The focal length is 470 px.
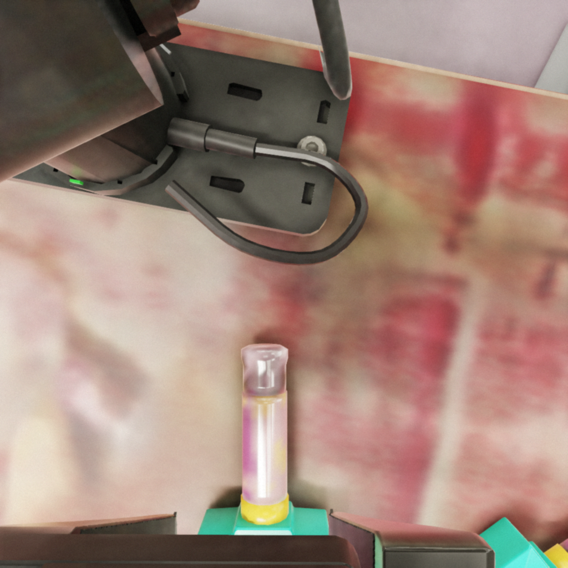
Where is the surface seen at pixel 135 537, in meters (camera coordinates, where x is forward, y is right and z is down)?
(0.077, -0.024, 0.041)

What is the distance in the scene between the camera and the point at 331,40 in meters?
0.156

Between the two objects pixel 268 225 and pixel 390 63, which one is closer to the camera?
pixel 268 225

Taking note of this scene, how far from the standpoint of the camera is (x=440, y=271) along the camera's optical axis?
0.737 feet

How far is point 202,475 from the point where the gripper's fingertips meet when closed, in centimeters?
8.4

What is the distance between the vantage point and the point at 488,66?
0.852 metres

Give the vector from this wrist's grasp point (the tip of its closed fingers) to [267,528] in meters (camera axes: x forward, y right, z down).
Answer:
(0.051, 0.003, 0.025)

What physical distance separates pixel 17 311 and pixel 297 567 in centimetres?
20.9

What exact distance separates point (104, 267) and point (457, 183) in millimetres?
175

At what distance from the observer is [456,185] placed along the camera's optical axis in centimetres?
22.5

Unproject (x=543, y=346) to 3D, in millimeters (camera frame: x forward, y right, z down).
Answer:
(224, 124, 30)

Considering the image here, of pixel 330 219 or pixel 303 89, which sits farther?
pixel 330 219

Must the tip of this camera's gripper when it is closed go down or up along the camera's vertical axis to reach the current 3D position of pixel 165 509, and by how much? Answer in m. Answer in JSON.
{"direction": "down", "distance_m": 0.030}

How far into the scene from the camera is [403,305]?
0.225 m

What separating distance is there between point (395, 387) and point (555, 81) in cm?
74.5

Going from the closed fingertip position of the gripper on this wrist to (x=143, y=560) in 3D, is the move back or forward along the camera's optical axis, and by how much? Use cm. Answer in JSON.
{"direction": "back", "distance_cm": 7.8}

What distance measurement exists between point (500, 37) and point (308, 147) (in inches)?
33.65

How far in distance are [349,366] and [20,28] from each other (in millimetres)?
186

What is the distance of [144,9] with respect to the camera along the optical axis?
93 mm

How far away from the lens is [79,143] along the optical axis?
107mm

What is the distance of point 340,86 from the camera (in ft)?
0.558

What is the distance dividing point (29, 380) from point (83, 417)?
32 mm

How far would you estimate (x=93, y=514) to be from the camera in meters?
0.226

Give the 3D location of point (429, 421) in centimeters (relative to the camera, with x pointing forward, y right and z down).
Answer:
(22.5, 7.0, 6.6)

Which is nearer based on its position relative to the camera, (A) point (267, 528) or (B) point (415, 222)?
(A) point (267, 528)
